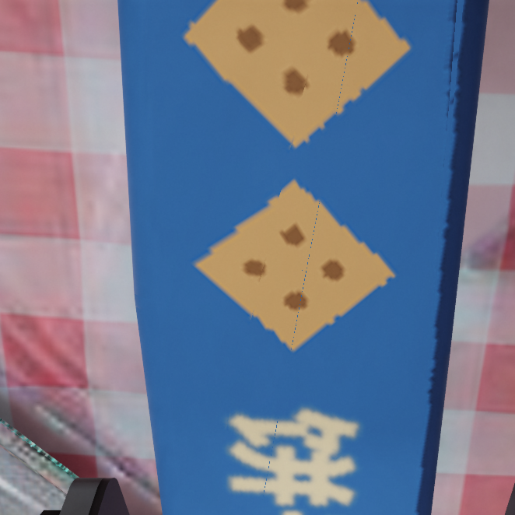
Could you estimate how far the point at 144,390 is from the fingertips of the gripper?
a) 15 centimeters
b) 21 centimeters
a) 15 centimeters

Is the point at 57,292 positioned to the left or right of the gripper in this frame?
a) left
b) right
a) left

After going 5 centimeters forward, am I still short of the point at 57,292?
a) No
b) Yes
b) Yes

